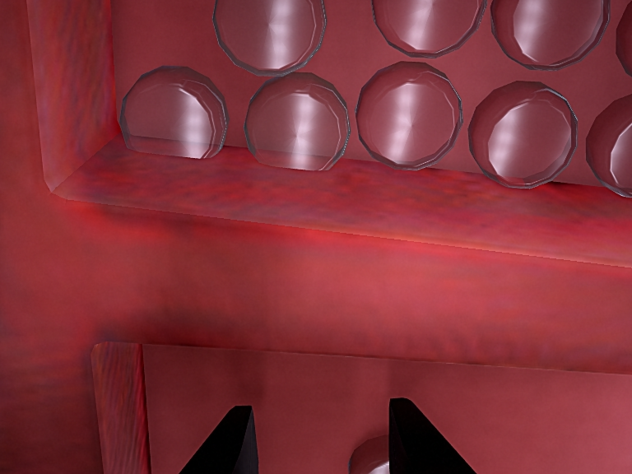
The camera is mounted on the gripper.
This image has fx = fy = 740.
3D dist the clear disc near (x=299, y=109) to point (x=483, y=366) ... 2.1 inches
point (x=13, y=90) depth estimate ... 3.1 inches
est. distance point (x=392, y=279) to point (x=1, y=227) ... 1.8 inches
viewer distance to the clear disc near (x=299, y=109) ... 3.8 inches
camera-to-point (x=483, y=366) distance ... 4.8 inches
